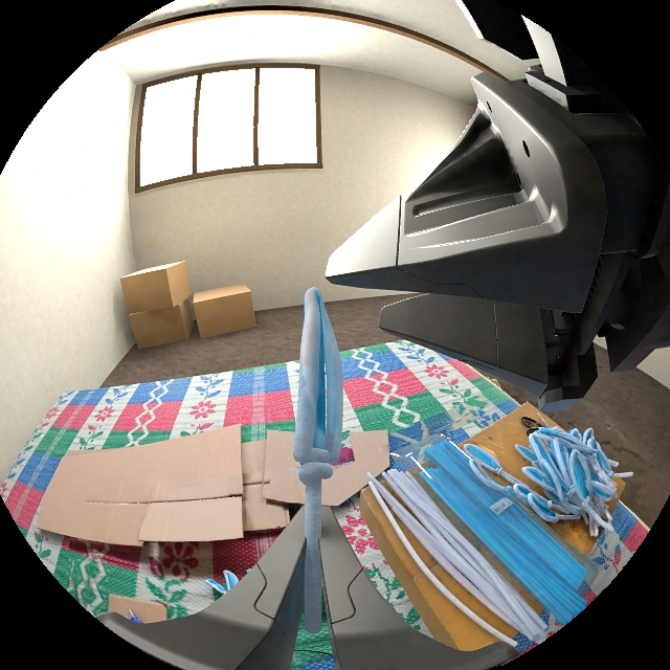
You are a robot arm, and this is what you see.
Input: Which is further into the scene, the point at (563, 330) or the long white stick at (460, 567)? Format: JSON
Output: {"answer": "long white stick at (460, 567)"}
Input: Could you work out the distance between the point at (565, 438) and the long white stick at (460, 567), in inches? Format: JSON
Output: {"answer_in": 9.0}
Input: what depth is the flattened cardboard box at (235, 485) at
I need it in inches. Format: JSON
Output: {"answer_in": 21.2}
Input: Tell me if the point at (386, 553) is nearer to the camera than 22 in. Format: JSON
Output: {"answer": true}
